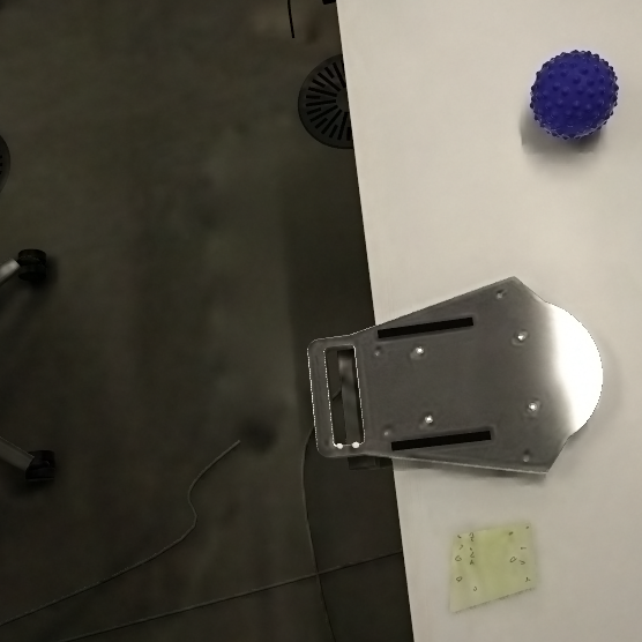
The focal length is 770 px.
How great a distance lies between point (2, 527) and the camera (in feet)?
4.83

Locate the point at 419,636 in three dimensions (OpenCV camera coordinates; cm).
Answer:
(9.2, 29.6, 71.9)

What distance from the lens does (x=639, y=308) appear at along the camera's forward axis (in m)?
0.76

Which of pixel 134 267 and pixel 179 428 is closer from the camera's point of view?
pixel 179 428

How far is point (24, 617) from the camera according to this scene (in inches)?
56.04

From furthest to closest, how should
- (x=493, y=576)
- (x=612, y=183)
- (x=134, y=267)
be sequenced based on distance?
(x=134, y=267) → (x=612, y=183) → (x=493, y=576)

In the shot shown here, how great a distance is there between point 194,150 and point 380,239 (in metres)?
0.89

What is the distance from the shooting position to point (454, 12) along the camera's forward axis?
2.871 feet

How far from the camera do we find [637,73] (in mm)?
822

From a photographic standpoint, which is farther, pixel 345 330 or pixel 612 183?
pixel 345 330

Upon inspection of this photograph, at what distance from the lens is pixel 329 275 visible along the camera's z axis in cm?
149.3

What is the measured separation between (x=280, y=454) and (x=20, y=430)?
1.733 feet

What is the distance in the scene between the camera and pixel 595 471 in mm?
731

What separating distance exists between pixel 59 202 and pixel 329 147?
582 mm

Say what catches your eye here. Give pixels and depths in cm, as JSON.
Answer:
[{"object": "purple ball", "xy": [583, 88], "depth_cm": 74.1}, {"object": "grey metal plate", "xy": [482, 366], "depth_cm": 75.1}, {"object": "pale yellow sticky note", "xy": [512, 569], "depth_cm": 71.9}, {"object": "chair", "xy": [4, 450], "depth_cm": 140.8}]

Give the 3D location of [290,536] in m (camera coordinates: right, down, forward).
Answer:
(-0.055, 0.387, 1.383)

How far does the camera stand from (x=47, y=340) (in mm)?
1556

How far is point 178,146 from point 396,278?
947mm
